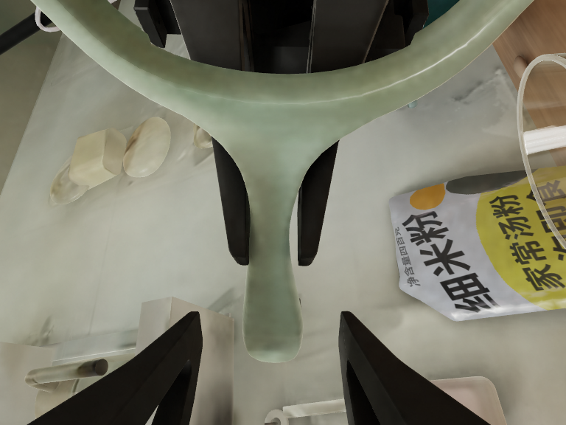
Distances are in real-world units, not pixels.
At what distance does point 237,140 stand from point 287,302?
5.0cm

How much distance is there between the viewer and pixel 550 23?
29.4 centimetres

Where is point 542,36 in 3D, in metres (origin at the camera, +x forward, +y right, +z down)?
(0.313, 0.227, -0.153)

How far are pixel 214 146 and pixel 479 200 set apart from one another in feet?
1.10

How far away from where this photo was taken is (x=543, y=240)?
0.980 ft

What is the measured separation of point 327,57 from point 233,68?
0.02 meters

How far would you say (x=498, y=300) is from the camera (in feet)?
1.00

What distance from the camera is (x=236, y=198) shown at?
77mm

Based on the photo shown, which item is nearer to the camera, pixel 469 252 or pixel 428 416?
pixel 428 416

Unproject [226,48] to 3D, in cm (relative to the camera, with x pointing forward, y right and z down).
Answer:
(7.4, -1.2, -3.4)

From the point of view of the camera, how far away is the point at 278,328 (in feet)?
0.34

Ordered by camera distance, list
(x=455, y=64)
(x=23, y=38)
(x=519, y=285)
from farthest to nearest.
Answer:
(x=23, y=38), (x=519, y=285), (x=455, y=64)

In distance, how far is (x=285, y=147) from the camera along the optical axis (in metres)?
0.06

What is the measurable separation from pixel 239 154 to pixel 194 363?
0.244 feet

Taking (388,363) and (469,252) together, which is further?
(469,252)

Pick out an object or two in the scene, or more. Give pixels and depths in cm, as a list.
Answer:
- green peeler (298,115): 5.7 cm

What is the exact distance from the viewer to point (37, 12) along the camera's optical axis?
53.6 cm

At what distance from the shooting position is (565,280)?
0.28 meters
